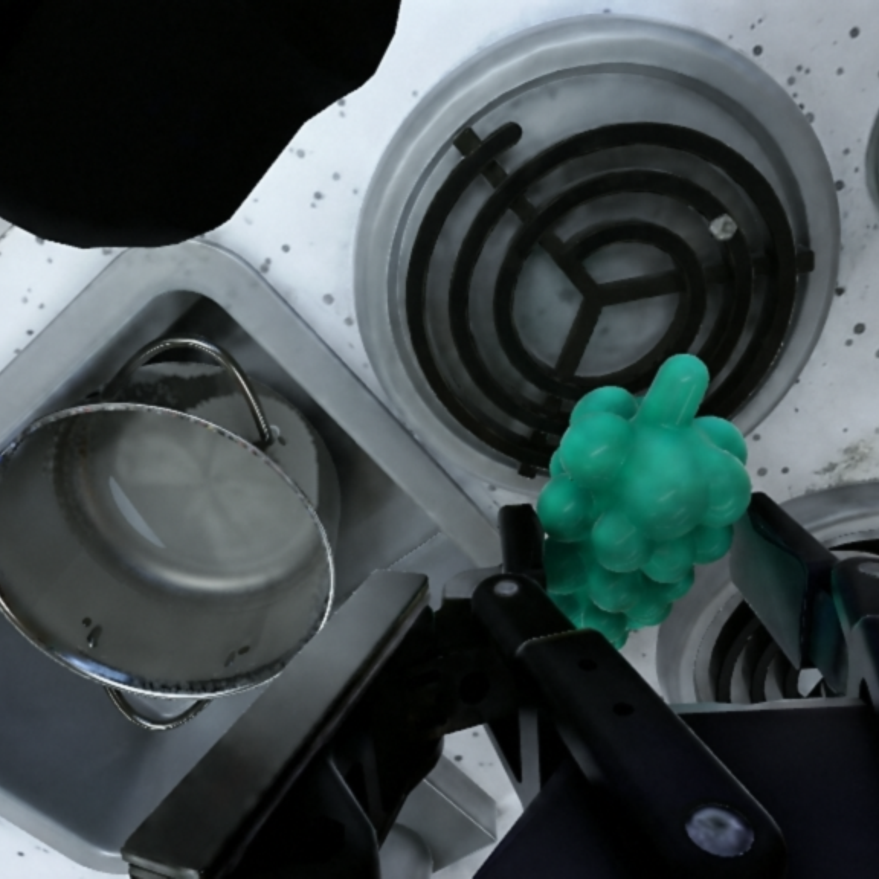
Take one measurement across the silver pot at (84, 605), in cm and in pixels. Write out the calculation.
Actual size ≈ 13.5 cm
Edges: (47, 654), (294, 407)
Apparent size = sqrt((294 - 47)^2 + (654 - 407)^2) = 349 px
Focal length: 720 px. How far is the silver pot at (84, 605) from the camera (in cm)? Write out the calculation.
Depth = focal length * actual size / apparent size = 720 * 13.5 / 349 = 27.9 cm
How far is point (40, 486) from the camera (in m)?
0.285
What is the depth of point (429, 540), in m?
0.324
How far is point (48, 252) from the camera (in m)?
0.203
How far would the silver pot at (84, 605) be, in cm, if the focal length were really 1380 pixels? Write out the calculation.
Depth = focal length * actual size / apparent size = 1380 * 13.5 / 349 = 53.4 cm
